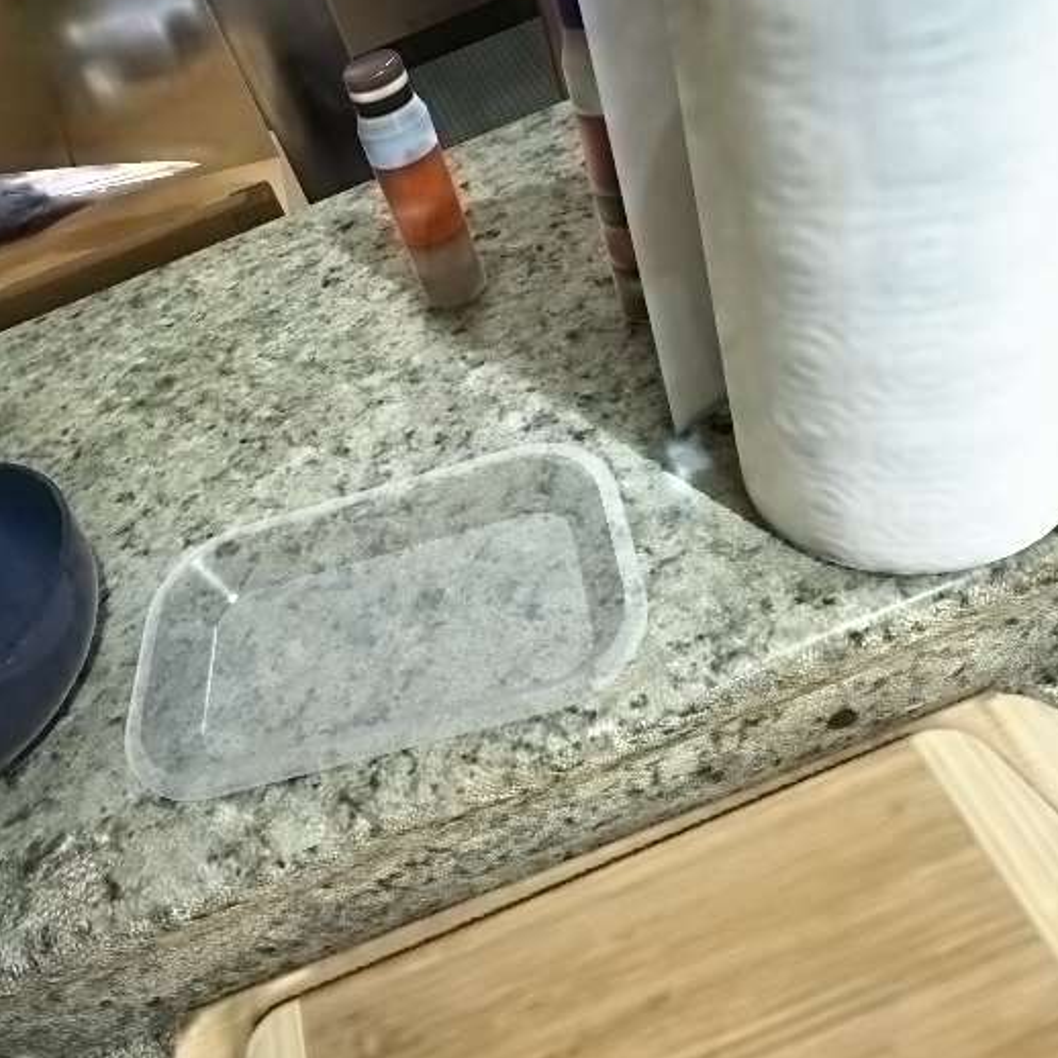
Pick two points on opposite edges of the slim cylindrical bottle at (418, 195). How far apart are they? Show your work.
Real span ≈ 14.1 cm
Edge pixels: (368, 53), (457, 304)
Span in the image = √((457 − 368)² + (304 − 53)²) = 266 px
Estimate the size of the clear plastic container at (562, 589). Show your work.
Real span ≈ 22.3 cm
Edge pixels: (132, 684), (635, 552)
Span in the image = √((635 − 132)² + (684 − 552)²) = 520 px
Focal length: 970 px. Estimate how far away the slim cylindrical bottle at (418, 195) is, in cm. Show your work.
Depth = focal length × real span / span in the image = 970 × 14.1 / 266 = 51.4 cm
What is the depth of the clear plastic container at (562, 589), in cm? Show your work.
Depth = focal length × real span / span in the image = 970 × 22.3 / 520 = 41.6 cm
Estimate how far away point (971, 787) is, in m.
0.397
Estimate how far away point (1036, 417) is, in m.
0.316
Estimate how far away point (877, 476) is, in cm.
33.6
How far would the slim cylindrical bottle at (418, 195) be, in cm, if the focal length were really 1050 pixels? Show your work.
Depth = focal length × real span / span in the image = 1050 × 14.1 / 266 = 55.7 cm
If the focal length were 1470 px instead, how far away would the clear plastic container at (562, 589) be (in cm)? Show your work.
Depth = focal length × real span / span in the image = 1470 × 22.3 / 520 = 63.0 cm
